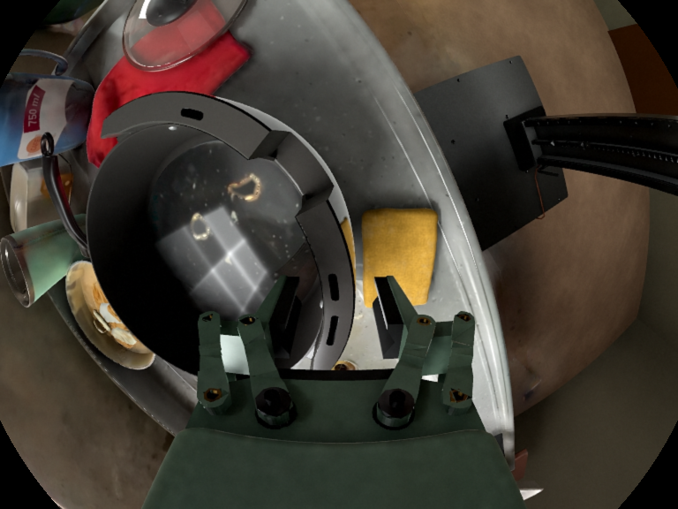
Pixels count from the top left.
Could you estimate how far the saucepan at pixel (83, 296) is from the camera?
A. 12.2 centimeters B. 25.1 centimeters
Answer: B
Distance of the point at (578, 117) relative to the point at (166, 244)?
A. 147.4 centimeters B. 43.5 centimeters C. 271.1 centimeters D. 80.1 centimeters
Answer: D
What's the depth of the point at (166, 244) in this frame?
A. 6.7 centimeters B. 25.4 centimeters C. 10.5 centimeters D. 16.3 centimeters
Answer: B
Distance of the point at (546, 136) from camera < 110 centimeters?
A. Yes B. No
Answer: A
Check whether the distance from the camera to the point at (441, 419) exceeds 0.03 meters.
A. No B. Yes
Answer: B
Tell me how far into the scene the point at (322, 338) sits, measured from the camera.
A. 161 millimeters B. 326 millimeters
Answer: A
